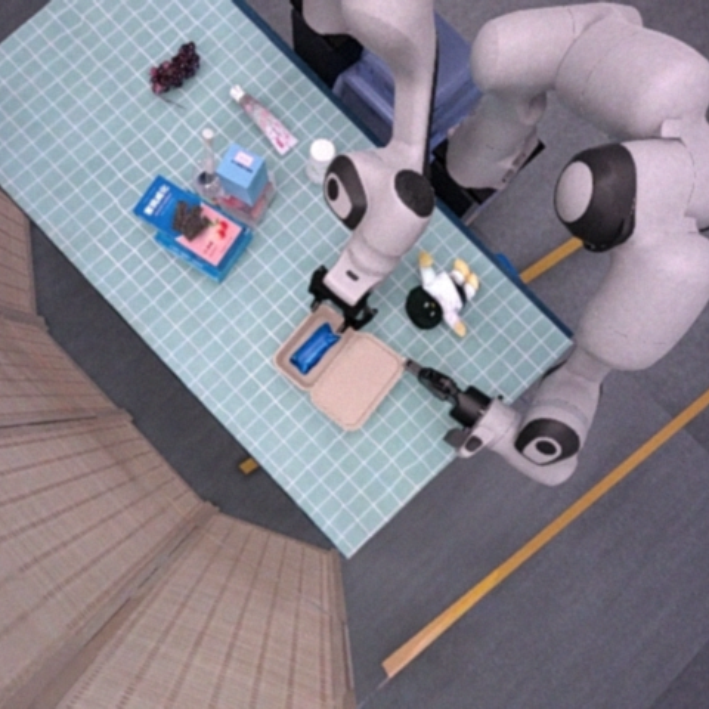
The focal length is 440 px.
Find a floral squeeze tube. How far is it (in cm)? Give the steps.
Location: (281, 144)
Edge pixels: (240, 98), (290, 149)
Span in pixels = sqrt((290 - 240)^2 + (149 - 98)^2) = 71 px
Real span: about 15.5 cm
Distance from the camera = focal length * real span / span in pixels = 440 * 15.5 / 71 = 96.1 cm
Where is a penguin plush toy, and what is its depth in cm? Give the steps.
Location: (429, 310)
Edge pixels: (415, 287), (466, 302)
Span in pixels = sqrt((466 - 415)^2 + (302 - 287)^2) = 53 px
Real span: about 12.1 cm
Distance from the camera = focal length * real span / span in pixels = 440 * 12.1 / 53 = 100.5 cm
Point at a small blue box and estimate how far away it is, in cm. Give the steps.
Location: (251, 173)
Edge pixels: (221, 161), (264, 186)
Span in pixels = sqrt((264 - 221)^2 + (186 - 161)^2) = 50 px
Real span: about 10.1 cm
Distance from the camera = focal length * real span / span in pixels = 440 * 10.1 / 50 = 88.9 cm
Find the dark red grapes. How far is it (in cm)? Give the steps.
Location: (180, 59)
Edge pixels: (150, 89), (196, 54)
Span in pixels = sqrt((196 - 150)^2 + (89 - 54)^2) = 58 px
Real span: about 13.2 cm
Distance from the camera = focal length * real span / span in pixels = 440 * 13.2 / 58 = 100.1 cm
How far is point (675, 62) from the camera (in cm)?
47.1
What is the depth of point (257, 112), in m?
1.011
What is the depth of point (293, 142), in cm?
103.3
